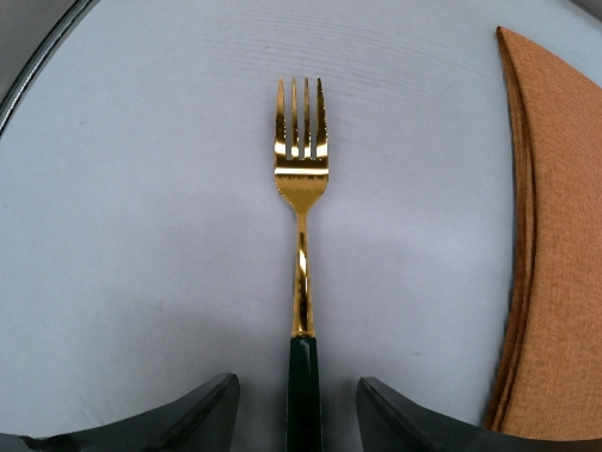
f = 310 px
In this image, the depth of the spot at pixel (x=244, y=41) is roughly 16.1 centimetres.
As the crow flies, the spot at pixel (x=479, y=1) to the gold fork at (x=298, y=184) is 22.8 centimetres.
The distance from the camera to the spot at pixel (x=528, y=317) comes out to 10.3 centimetres.
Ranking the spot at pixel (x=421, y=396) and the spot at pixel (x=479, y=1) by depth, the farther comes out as the spot at pixel (x=479, y=1).
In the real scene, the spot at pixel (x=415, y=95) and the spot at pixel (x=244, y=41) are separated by 10.4 centimetres, point to point.
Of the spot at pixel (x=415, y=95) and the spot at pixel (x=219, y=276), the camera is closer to the spot at pixel (x=219, y=276).
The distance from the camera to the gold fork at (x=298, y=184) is 13.3 centimetres.
